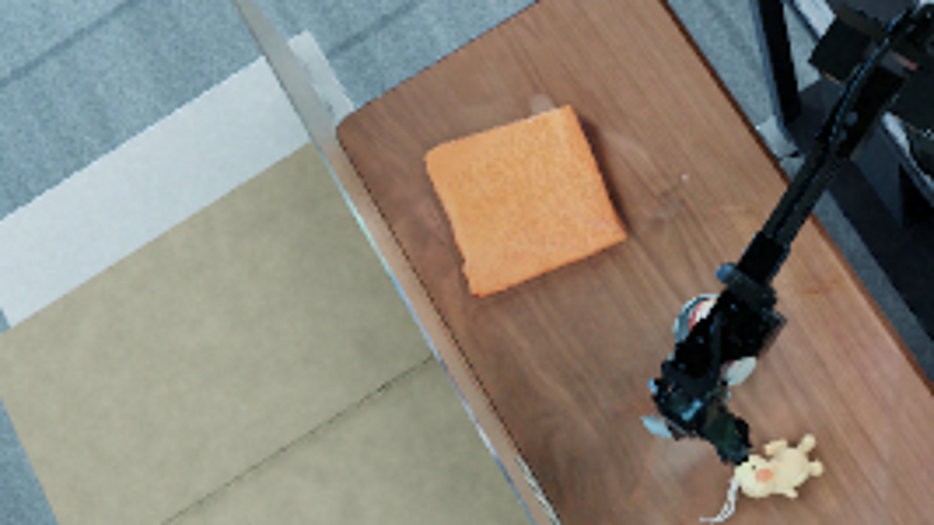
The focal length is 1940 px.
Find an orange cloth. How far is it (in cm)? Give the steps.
Position in the image: (529, 222)
Edge pixels: (451, 224), (598, 172)
Apparent span = √((598 - 451)² + (224 - 172)²) = 156 px
Actual span ≈ 14.5 cm
Distance from the camera = focal length · actual span / apparent span = 1940 · 14.5 / 156 = 180.3 cm
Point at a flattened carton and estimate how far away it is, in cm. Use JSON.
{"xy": [470, 400], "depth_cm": 159.9}
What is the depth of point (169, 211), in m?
2.00
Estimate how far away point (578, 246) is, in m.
1.76
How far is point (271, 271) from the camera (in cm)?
180.3
